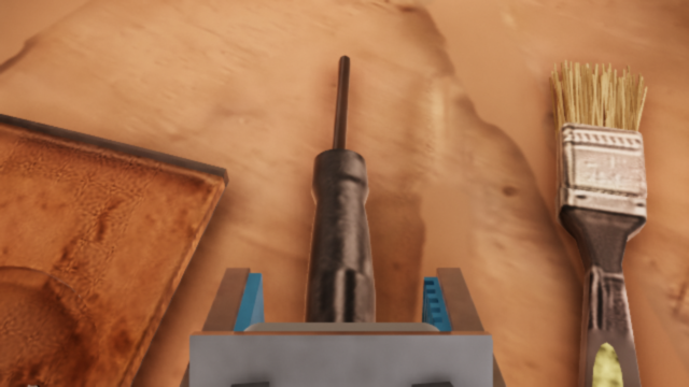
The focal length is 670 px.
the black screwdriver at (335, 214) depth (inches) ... 7.6
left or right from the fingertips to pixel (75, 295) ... left
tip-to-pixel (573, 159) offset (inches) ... right 2.9; up 0.8; forward 2.3
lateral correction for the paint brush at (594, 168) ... right
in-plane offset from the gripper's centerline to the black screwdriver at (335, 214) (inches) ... left 0.1; up 0.5
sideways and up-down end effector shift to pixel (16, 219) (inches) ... left 3.7; up 0.4
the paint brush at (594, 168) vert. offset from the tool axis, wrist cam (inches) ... up 0.7
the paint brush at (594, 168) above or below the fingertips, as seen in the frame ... above
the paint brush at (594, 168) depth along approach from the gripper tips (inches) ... 2.2
